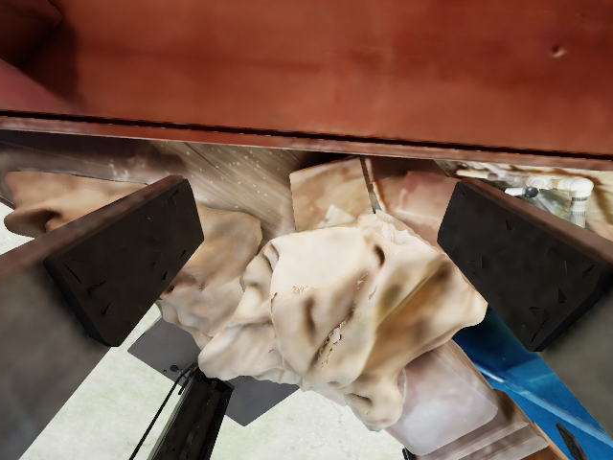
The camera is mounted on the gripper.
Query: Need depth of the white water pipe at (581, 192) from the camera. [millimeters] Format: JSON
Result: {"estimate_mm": 483}
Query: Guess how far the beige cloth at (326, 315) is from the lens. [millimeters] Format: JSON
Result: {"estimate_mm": 118}
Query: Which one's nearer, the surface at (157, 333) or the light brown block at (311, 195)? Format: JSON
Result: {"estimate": "light brown block at (311, 195)"}
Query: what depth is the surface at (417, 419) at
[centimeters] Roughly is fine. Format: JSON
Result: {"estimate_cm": 17}
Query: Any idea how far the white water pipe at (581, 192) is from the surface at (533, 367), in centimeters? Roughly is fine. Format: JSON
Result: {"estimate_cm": 59}
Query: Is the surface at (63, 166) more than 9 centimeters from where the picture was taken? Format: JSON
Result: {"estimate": true}
